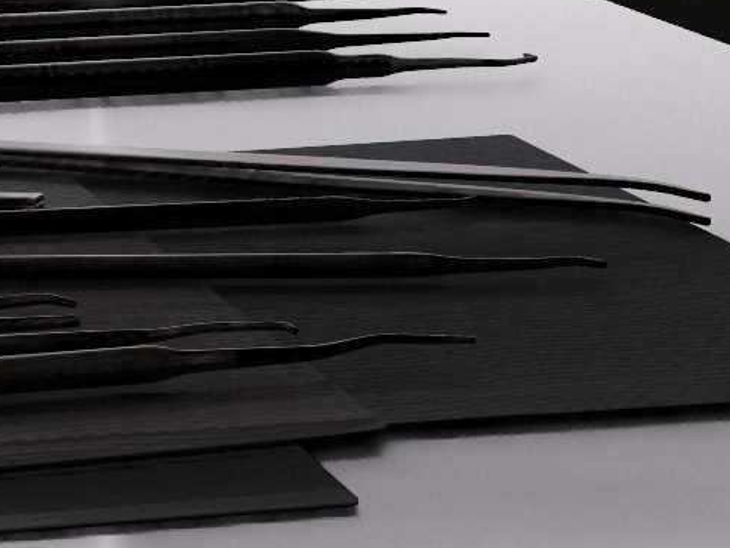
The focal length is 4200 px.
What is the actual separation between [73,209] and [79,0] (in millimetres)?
283

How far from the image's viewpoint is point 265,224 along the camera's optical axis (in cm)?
66.8

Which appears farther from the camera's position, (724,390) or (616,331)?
(616,331)

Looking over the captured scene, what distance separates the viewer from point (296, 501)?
19.41 inches

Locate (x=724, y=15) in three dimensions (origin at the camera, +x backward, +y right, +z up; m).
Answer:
(-1.911, 0.164, 0.118)

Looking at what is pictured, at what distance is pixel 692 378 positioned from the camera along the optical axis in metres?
0.55

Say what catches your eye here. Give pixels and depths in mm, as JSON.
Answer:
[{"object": "metal dental instrument", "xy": [233, 270], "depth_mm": 621}, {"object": "dark steel instrument", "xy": [194, 215], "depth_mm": 665}, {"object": "tweezers", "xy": [160, 163], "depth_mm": 709}]

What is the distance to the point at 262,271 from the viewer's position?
2.036 ft

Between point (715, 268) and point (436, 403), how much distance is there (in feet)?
0.33

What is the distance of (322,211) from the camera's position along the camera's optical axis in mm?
668

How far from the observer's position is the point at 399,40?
2.887ft

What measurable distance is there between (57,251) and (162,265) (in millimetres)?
33

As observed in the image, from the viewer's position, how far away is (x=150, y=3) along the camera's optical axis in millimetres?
945

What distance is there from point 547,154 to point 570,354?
0.17 m

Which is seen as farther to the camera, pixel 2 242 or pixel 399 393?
pixel 2 242

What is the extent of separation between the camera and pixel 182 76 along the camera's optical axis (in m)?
0.82

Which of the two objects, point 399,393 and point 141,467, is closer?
point 141,467

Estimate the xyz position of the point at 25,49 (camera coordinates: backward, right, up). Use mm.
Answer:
(-858, -69, 46)
